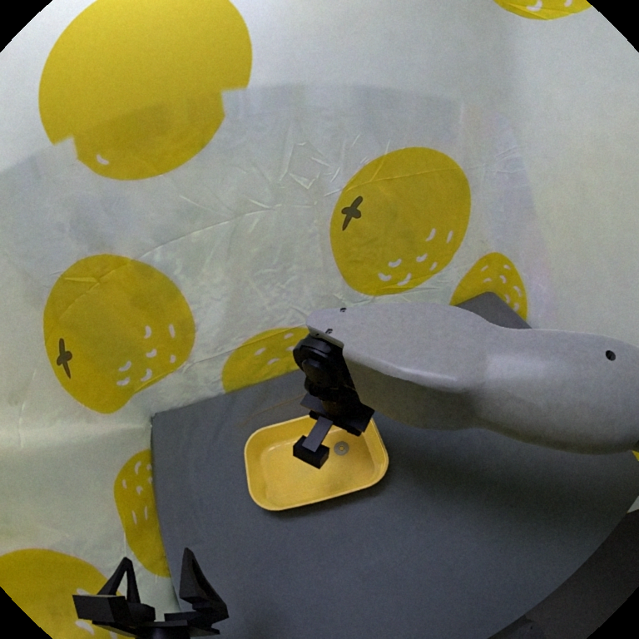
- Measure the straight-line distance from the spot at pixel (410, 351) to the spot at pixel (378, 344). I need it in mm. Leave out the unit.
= 29
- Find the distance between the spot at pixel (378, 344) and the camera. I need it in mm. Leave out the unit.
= 234
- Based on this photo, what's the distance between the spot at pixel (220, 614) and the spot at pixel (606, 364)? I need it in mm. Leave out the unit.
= 403
